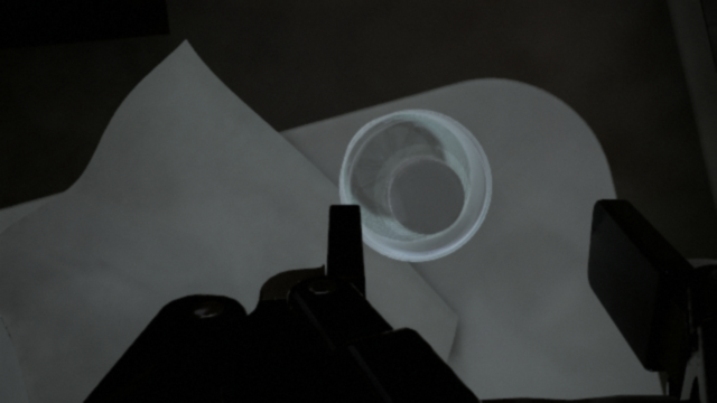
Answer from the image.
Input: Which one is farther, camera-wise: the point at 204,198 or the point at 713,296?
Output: The point at 204,198
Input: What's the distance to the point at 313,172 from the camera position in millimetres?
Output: 446 mm
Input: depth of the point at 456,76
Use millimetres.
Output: 1176 mm
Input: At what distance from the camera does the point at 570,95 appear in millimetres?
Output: 1181 mm
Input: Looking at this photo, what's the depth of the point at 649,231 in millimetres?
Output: 144 mm
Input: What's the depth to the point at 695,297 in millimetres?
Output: 114 mm
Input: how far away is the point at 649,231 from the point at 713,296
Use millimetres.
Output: 31 mm
